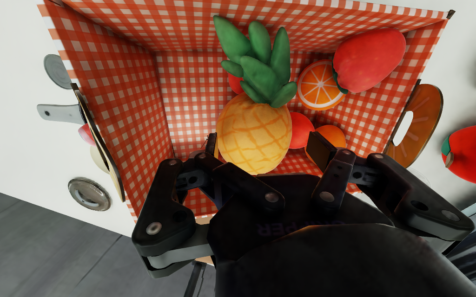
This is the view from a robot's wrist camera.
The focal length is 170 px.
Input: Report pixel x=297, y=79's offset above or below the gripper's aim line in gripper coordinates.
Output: The gripper should go 43 mm up.
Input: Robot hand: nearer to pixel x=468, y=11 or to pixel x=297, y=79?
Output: Closest is pixel x=297, y=79.
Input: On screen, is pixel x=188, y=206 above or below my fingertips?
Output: In the photo, pixel x=188, y=206 is below the fingertips.
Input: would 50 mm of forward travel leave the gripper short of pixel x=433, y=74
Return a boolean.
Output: True
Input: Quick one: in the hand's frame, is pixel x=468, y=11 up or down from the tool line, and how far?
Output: Shift 111 mm up.
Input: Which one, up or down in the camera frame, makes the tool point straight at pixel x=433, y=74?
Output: The gripper should go up.
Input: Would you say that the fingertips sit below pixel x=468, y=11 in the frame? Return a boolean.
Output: True.
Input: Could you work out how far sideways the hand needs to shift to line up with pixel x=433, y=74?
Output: Around 230 mm right.
